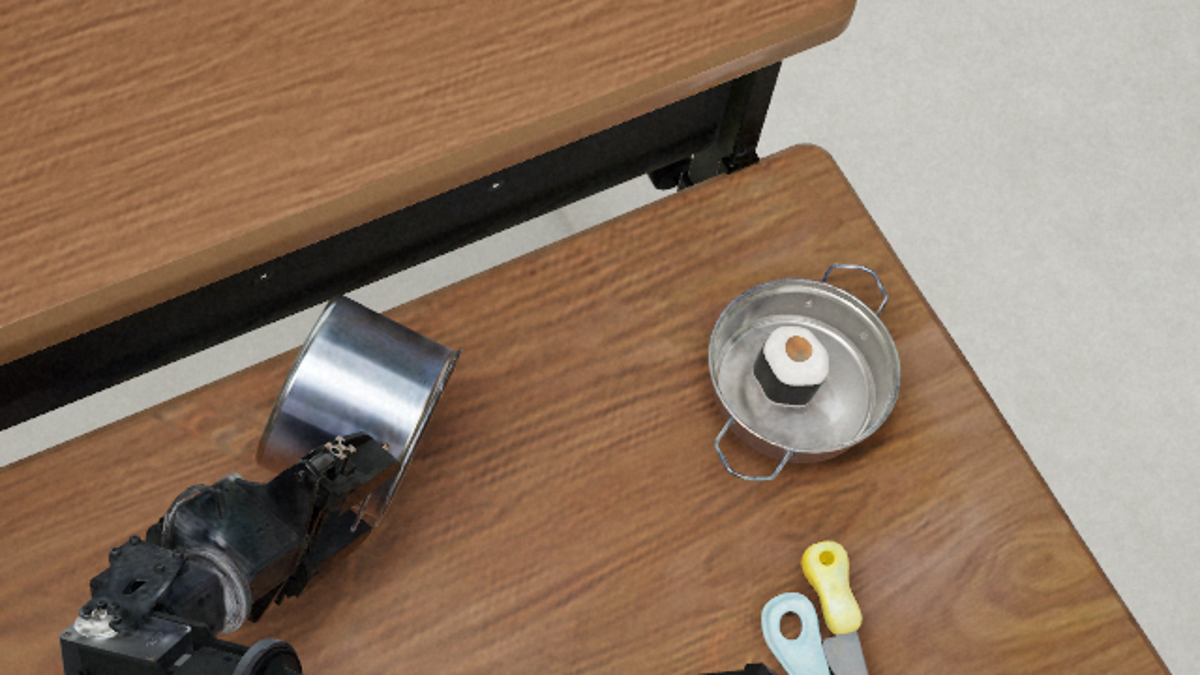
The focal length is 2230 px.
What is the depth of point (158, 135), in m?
1.063
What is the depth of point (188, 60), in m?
1.085
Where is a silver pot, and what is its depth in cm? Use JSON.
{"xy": [867, 370], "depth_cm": 119.2}
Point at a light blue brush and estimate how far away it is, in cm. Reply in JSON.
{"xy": [794, 651], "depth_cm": 111.2}
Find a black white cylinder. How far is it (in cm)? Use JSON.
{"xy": [788, 362], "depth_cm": 114.7}
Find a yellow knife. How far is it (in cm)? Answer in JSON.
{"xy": [837, 621], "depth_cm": 111.1}
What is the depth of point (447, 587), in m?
1.110
